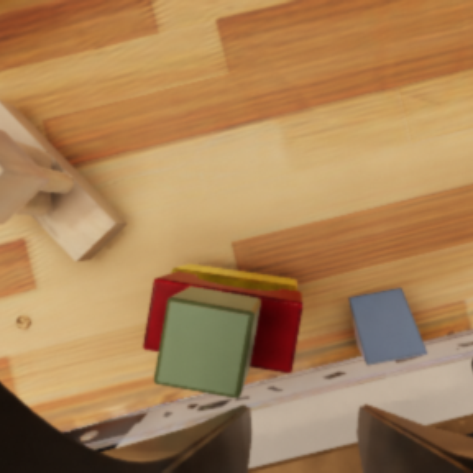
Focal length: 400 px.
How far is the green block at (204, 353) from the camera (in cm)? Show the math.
Physical span ~ 3.5 cm
Edges: (198, 390), (216, 290)
Span in pixels = sqrt((216 - 198)**2 + (390 - 290)**2) = 102 px
Depth = focal length * physical span / span in pixels = 400 * 3.5 / 102 = 13.7 cm
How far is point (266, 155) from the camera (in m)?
0.220
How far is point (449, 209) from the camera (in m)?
0.220
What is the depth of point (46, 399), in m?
0.221
